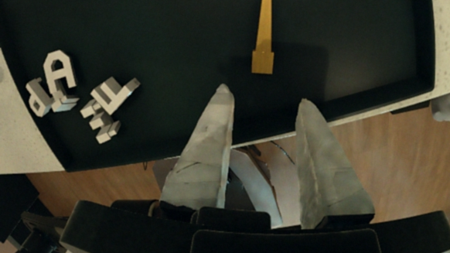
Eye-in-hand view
How far must the arm move sideways so the gripper is aligned with the point at [425, 23]? Reply in plain English. Answer: In the left-right direction, the point at [425, 23] is displaced from the claw by 10.9 centimetres to the right.
How far must the arm move sideways so the gripper is aligned with the letter at [53, 75]? Reply in plain English. Answer: In the left-right direction, the letter at [53, 75] is displaced from the claw by 15.7 centimetres to the left.
How far must the arm move sideways so the gripper is aligned with the point at [414, 34]? Reply in plain English. Answer: In the left-right direction, the point at [414, 34] is displaced from the claw by 10.8 centimetres to the right.
How far must the arm move sideways so the gripper is aligned with the point at [110, 79]? Reply in plain English. Answer: In the left-right direction, the point at [110, 79] is displaced from the claw by 10.8 centimetres to the left.
How much further along its pointing direction must the tool tip go to reach the level of the wedge at [265, 55]? Reply in plain English. Answer: Measured along the approach axis, the fingertips are short of the wedge at [265, 55] by 3.7 centimetres.
Ignoring left-right and up-down, how far ahead of the fingers along the tool axis is the letter at [53, 75]? Reply in plain English. Answer: The along-axis distance from the fingertips to the letter at [53, 75] works out to 2.1 centimetres.
